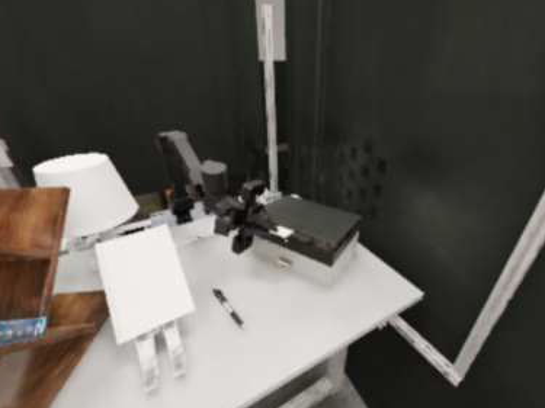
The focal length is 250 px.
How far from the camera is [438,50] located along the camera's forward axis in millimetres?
477

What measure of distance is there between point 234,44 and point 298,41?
48.3 centimetres

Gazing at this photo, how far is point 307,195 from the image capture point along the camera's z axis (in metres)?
1.468

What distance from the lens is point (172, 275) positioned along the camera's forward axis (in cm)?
51.4

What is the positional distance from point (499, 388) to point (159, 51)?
1.843 meters

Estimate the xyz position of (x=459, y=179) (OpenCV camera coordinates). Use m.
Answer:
(0.391, -0.051, 0.483)

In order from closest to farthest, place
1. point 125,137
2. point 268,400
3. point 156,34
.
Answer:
1. point 268,400
2. point 156,34
3. point 125,137

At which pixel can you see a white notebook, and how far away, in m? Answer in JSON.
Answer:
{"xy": [153, 288], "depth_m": 0.495}

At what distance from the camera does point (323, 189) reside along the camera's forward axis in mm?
996

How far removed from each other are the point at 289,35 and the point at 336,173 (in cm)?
82.4

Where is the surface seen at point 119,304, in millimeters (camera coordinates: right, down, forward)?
(-273, 182, 474)

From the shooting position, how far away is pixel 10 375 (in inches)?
18.43

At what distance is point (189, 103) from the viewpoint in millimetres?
1538

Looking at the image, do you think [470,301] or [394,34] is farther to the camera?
[394,34]

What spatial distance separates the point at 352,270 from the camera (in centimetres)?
64.0

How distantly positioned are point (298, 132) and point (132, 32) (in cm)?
96.1

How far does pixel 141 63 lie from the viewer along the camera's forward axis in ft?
4.452

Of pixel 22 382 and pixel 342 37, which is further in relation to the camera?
pixel 342 37
